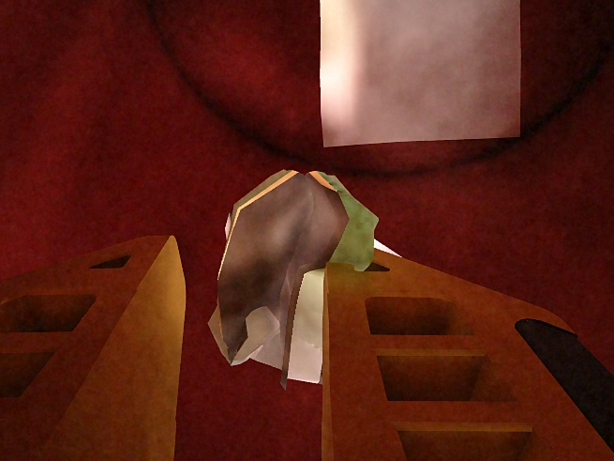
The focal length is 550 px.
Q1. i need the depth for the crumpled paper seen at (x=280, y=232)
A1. approx. 8.0cm

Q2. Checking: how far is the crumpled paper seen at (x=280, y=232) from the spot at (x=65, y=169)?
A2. approx. 10.9cm

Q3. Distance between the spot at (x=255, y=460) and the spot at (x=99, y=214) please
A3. approx. 8.9cm

